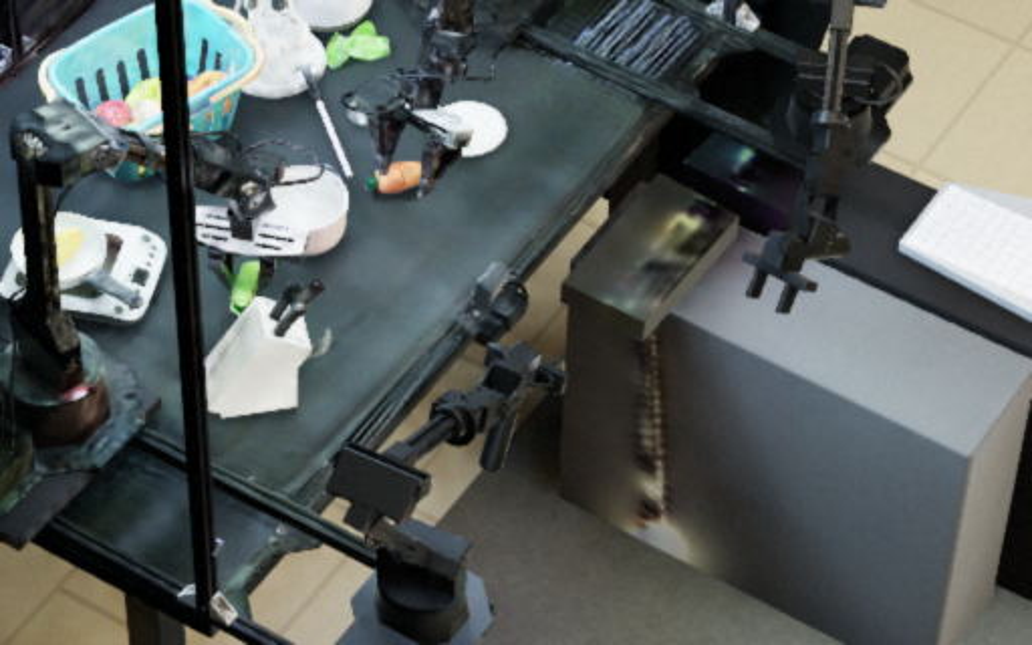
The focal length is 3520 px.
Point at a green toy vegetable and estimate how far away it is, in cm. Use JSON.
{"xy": [363, 49], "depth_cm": 465.9}
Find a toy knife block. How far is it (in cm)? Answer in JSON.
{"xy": [238, 371], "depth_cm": 418.5}
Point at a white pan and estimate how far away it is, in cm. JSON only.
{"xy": [91, 261], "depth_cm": 436.2}
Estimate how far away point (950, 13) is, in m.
5.888
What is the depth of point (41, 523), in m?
4.092
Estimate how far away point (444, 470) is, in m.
5.187
